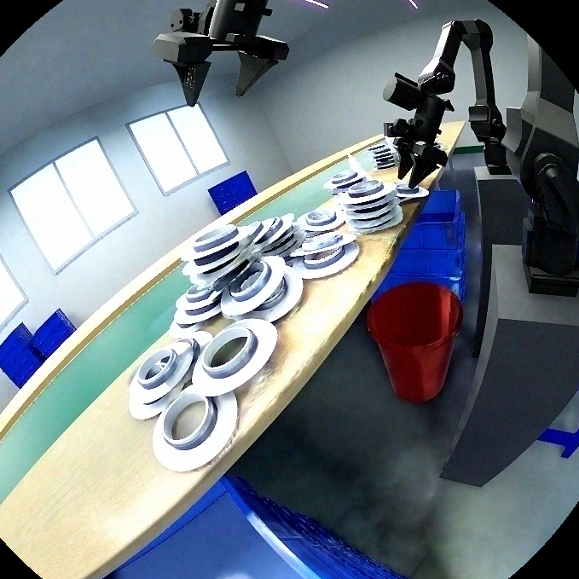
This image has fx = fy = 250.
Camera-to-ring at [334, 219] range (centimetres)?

50.7 cm

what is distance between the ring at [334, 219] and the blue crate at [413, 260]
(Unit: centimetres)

43.8 cm

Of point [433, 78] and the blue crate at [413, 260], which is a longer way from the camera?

The blue crate at [413, 260]

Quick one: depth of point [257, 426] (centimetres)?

20.3 cm

